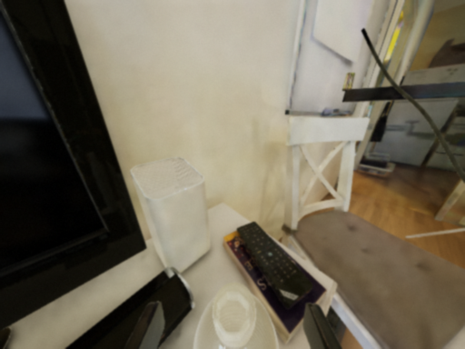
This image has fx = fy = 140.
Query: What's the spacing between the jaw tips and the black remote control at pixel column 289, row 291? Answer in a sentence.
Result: I'd put it at 170 millimeters.
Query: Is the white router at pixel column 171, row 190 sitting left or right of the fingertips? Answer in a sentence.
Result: It's left for the white router at pixel column 171, row 190.
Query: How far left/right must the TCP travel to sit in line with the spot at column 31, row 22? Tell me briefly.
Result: Close to 191 millimeters left.
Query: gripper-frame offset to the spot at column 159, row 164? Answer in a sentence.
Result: Travel 147 millimeters left, 55 millimeters up and 196 millimeters forward.
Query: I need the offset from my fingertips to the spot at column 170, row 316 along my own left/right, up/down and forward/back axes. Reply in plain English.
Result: 84 millimeters left, 126 millimeters down and 57 millimeters forward in the gripper frame.
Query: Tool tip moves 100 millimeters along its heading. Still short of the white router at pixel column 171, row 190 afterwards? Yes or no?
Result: Yes
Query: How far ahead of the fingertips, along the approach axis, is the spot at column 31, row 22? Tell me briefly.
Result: Roughly 87 millimeters.
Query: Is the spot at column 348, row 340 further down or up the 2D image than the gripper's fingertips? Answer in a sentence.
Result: The spot at column 348, row 340 is further down in the 2D image.
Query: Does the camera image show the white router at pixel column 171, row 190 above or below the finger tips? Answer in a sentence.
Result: In the camera image, the white router at pixel column 171, row 190 is above the finger tips.
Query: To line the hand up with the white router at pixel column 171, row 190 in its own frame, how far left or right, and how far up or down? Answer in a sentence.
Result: To center the white router at pixel column 171, row 190 on the tool axis, the gripper moves 101 millimeters left and 23 millimeters up.
